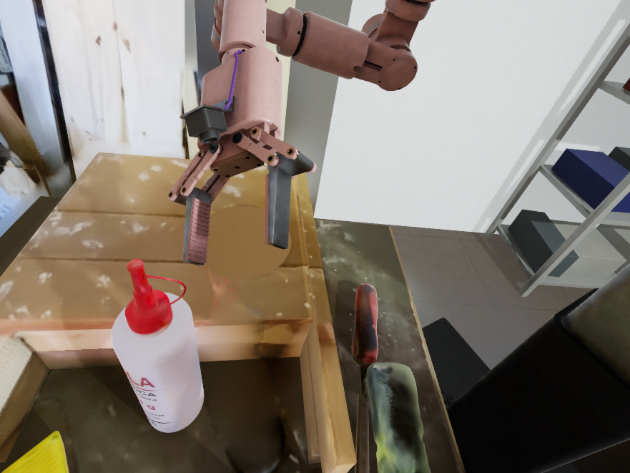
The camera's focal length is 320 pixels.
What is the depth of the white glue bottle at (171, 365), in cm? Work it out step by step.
Actual size ~ 6.6 cm
Edge pixels: (125, 373), (199, 361)
Size in the image = sqrt((199 - 125)**2 + (373 - 361)**2) = 75 px
Distance from the camera = focal length * actual size / size in the image = 320 * 6.6 / 75 = 28.2 cm
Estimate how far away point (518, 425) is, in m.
0.521
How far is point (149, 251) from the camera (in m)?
0.380
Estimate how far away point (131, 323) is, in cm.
23.5
